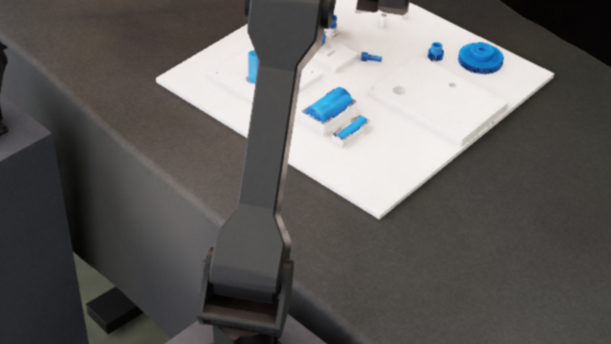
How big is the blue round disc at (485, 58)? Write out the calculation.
True size ≈ 6.3 cm
Edges: (458, 58), (503, 58)
Size in pixels = 503 - 458 = 45 px
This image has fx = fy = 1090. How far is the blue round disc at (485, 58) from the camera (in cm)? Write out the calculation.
Distance = focal length × true size / size in pixels = 1090 × 6.3 / 45 = 152.6 cm
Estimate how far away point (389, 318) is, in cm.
117.7
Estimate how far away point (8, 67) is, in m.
1.543
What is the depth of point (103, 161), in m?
1.431
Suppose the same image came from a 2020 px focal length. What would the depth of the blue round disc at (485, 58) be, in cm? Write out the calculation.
Distance = focal length × true size / size in pixels = 2020 × 6.3 / 45 = 282.8 cm
